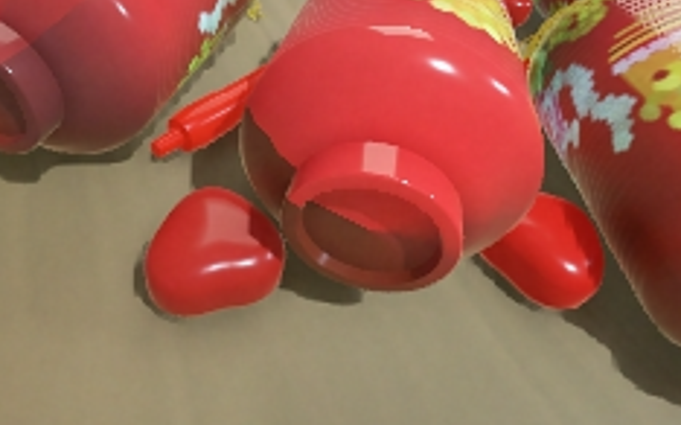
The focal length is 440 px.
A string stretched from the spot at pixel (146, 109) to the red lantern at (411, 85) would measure four inches.
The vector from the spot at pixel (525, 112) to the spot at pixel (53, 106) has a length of six inches.
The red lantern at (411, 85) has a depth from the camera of five inches.
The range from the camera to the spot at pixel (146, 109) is seven inches.
